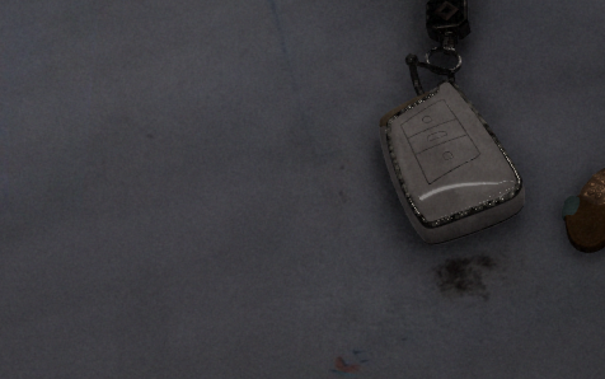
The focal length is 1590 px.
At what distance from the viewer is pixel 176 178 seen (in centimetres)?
60.5

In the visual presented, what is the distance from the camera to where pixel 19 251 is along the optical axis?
0.59m

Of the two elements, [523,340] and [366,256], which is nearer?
[523,340]

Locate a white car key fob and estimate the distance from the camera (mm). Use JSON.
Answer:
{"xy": [474, 172], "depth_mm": 550}

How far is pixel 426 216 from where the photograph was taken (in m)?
0.54

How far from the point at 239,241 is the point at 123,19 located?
0.15 metres

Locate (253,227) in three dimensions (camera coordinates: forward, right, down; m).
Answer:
(0.577, -0.018, 0.014)

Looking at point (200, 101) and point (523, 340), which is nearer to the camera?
point (523, 340)

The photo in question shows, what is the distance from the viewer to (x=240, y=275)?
56.2 centimetres

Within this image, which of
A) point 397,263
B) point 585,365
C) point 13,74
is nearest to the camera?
point 585,365

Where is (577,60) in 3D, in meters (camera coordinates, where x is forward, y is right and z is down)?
(0.603, 0.105, -0.049)

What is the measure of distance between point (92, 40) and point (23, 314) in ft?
0.50

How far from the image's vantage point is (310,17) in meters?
0.66

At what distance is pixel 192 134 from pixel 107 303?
8.7 cm

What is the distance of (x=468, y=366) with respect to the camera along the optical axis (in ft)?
1.68

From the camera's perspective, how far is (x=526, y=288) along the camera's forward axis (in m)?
0.53

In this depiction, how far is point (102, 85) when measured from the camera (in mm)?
655

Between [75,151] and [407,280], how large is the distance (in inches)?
6.26
